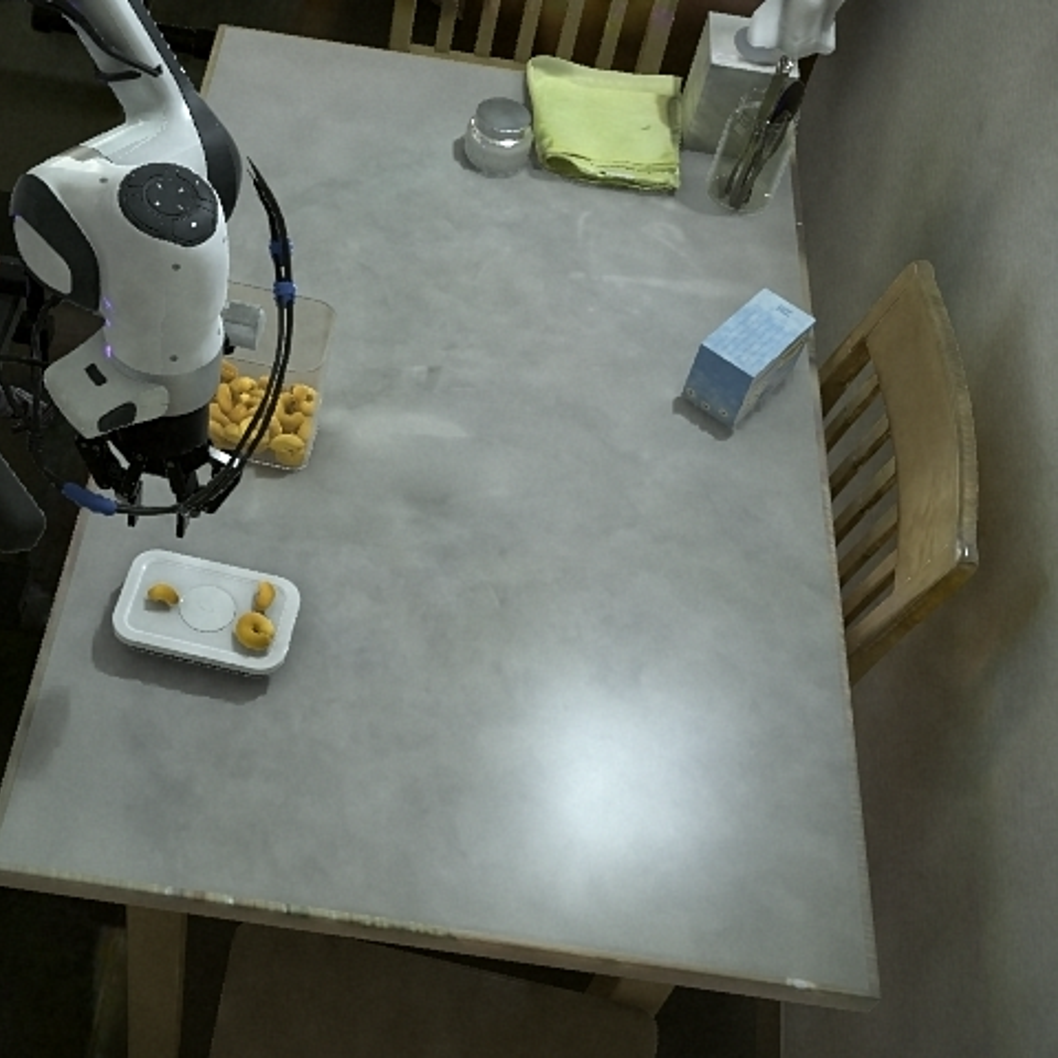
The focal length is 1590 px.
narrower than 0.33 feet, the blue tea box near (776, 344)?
no
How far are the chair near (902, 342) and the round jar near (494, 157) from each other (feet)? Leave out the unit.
2
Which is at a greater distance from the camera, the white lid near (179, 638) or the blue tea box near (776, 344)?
blue tea box
